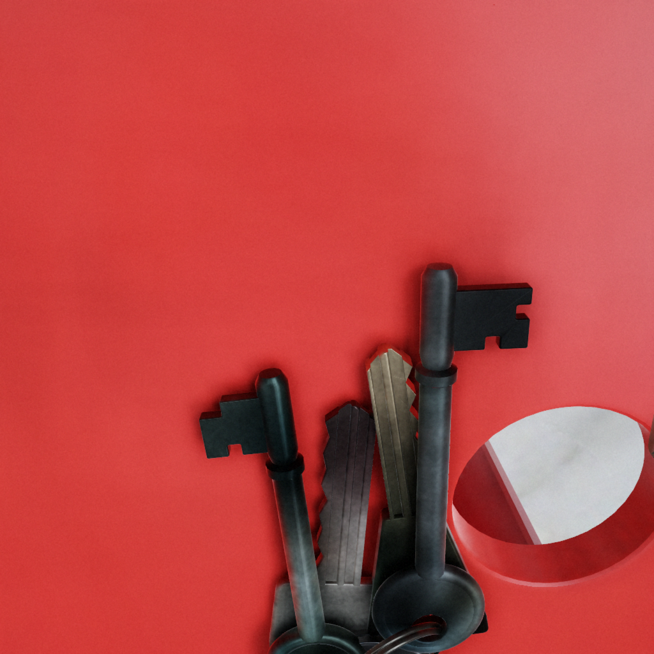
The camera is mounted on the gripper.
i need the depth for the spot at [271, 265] 96 mm
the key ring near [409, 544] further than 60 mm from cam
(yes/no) yes
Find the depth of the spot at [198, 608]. 122 mm
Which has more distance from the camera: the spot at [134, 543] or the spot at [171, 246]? the spot at [134, 543]
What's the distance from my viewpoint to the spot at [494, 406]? 106 mm
